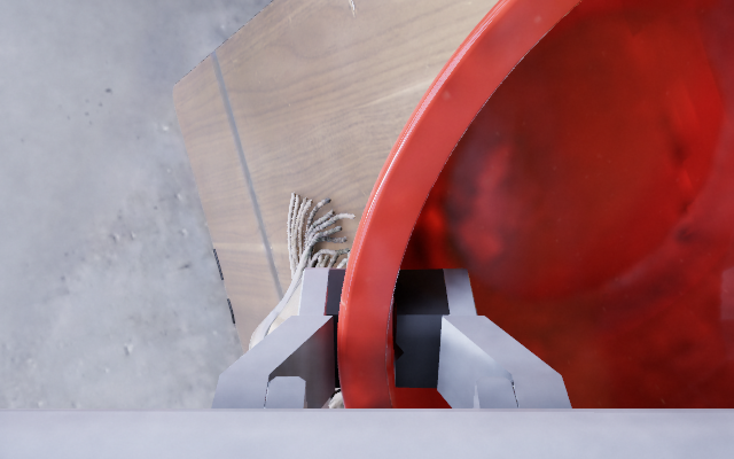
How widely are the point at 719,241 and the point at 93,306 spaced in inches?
34.29

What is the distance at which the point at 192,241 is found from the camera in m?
1.005

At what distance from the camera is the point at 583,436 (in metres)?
0.094

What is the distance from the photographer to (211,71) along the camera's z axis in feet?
2.671

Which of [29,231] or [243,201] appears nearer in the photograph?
[243,201]

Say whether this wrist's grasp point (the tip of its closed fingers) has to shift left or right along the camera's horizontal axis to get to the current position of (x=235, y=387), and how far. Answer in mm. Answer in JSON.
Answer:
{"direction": "left", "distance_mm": 24}

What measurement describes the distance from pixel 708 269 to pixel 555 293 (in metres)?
0.047

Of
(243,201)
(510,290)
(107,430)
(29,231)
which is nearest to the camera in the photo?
(107,430)

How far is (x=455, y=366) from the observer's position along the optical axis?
13.1cm

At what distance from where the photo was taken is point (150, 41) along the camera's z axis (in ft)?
3.228

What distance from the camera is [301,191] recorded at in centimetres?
68.4

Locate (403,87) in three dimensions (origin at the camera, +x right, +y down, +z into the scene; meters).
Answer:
(0.024, -0.093, 0.483)

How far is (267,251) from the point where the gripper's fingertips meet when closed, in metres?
0.673

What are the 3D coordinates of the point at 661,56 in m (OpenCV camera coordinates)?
(0.073, -0.043, 0.182)

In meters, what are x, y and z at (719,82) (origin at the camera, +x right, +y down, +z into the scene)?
(0.092, -0.039, 0.192)

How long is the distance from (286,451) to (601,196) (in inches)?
5.33

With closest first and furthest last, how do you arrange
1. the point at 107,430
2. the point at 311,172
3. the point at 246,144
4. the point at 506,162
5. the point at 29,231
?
the point at 107,430, the point at 506,162, the point at 311,172, the point at 246,144, the point at 29,231

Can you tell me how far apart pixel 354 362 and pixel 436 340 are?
0.015m

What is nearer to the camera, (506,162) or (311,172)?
(506,162)

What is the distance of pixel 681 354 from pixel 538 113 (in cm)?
9.1

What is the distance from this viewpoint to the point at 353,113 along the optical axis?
0.552 m

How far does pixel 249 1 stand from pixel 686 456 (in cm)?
103.5

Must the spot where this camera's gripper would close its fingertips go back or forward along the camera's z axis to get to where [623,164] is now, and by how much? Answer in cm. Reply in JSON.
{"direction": "forward", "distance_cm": 4.5}

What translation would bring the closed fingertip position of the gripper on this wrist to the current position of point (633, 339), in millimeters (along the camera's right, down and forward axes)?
(76, 20, 67)

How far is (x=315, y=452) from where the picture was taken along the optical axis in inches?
3.62

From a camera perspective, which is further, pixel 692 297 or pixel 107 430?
pixel 692 297

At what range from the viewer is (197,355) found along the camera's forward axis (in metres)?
1.007
